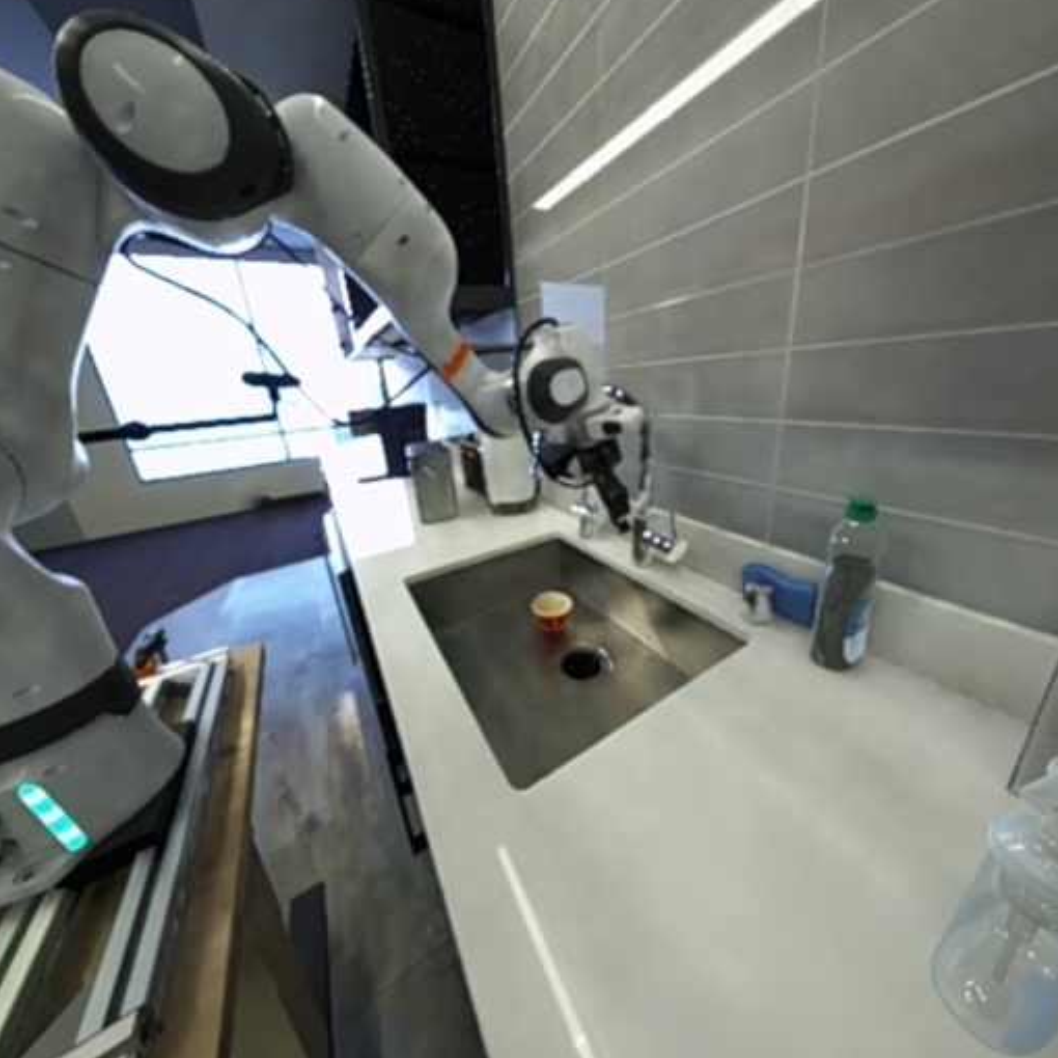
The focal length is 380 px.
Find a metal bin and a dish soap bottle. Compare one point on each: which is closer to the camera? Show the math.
Metal bin: pixel (440, 494), depth ≈ 115.0 cm
Dish soap bottle: pixel (847, 559), depth ≈ 46.5 cm
Compare the depths: 46.5 < 115.0
Closer: dish soap bottle
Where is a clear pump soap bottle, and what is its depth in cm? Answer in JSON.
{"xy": [1034, 957], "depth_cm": 20.8}
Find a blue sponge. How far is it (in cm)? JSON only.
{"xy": [799, 602], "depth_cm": 58.2}
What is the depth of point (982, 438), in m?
0.410
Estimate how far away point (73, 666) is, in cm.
34.2
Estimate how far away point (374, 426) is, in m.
1.697
